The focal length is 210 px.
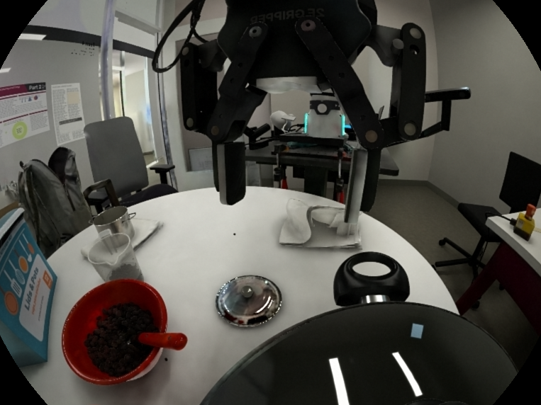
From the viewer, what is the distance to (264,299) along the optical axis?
26.6 cm

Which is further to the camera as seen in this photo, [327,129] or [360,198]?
[327,129]

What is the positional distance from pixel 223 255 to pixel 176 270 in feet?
0.30

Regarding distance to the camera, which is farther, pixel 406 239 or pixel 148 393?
pixel 406 239

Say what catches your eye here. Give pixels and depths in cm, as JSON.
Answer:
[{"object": "black pot", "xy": [349, 292], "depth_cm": 16.7}, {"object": "red bowl", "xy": [145, 298], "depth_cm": 22.9}, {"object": "white towel", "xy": [301, 232], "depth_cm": 40.6}, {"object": "backpack", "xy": [60, 202], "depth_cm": 53.1}]

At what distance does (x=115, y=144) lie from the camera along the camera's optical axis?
3.719ft

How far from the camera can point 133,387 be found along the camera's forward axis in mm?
135

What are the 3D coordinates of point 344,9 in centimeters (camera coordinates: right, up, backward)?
(3.5, 9.1, -6.3)

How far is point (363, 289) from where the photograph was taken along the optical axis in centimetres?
16.4

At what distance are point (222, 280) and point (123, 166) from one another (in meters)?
1.37

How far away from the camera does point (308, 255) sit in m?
0.37

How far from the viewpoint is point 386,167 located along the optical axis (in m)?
0.56

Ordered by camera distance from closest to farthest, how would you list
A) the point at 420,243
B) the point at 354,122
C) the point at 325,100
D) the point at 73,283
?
the point at 354,122, the point at 73,283, the point at 325,100, the point at 420,243

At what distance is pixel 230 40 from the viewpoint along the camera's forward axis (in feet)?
0.29

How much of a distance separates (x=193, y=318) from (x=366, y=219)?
427mm

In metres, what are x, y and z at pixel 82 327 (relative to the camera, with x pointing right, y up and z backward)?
(-0.256, -0.171, -0.162)

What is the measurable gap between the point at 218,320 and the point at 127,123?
5.066 ft

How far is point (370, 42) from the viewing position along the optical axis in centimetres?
7.1
